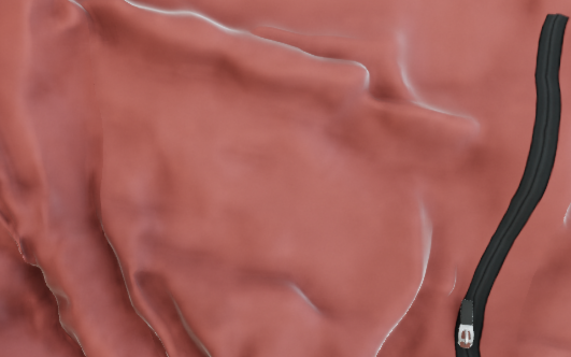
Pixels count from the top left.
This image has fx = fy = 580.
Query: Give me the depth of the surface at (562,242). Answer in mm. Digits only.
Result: 256
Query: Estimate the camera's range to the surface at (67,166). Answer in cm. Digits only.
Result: 21.6
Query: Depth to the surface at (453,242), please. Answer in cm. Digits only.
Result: 25.8
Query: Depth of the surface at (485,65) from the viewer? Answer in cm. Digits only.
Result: 26.3
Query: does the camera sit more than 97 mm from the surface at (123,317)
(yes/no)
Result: yes
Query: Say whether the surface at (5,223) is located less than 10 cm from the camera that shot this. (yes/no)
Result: no
